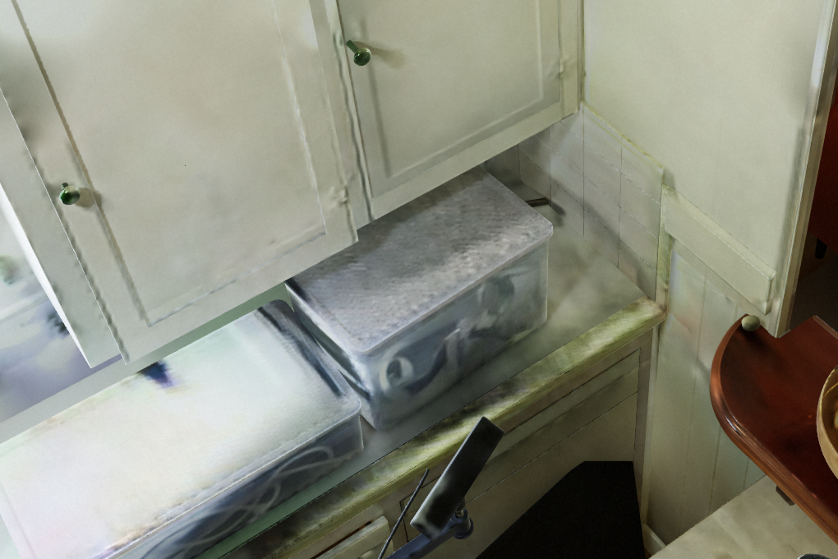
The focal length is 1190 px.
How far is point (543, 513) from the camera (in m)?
2.435
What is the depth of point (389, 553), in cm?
216.4
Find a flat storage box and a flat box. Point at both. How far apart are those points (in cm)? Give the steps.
Flat storage box: pixel (175, 436), depth: about 197.5 cm
Flat box: pixel (260, 491), depth: about 196.7 cm
Gap across the image: about 16.7 cm
Depth gap = 197.5 - 196.7 = 0.8 cm
Distance = sqrt(gap across the image^2 + depth gap^2) = sqrt(16.7^2 + 0.8^2) = 16.7 cm
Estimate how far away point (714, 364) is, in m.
1.961
